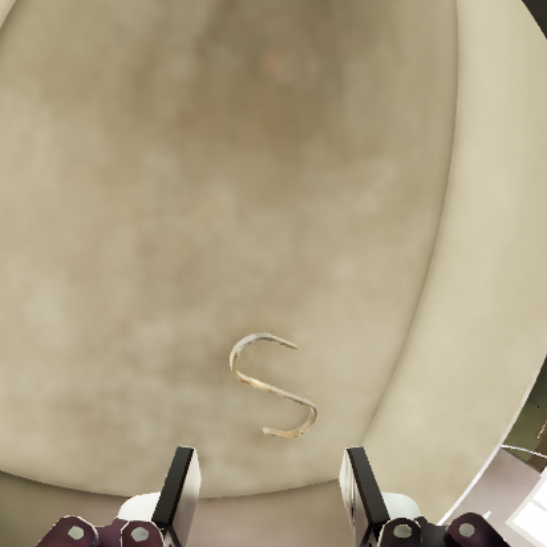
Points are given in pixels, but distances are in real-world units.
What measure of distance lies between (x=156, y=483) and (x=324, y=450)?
0.104 metres

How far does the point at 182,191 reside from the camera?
0.102 m

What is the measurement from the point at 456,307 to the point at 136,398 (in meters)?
0.163

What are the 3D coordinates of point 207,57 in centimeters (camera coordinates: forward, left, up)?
(9.1, 2.5, 8.2)

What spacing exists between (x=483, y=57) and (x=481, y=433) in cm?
21.5

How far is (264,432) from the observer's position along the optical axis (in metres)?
0.139

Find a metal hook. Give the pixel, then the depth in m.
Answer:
[271,337], 0.124 m

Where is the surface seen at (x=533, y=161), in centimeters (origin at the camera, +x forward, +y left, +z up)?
(10.0, -12.8, 5.1)

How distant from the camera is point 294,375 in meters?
0.141

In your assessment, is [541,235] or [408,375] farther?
[408,375]

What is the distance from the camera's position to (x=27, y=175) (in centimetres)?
7.8

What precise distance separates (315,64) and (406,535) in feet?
0.563

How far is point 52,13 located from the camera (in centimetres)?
6.1

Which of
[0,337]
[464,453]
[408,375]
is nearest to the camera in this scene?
[0,337]

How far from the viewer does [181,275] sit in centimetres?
10.9

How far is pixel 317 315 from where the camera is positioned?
0.137 m

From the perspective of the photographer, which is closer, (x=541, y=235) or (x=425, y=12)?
(x=541, y=235)

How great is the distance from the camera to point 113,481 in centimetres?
12.0
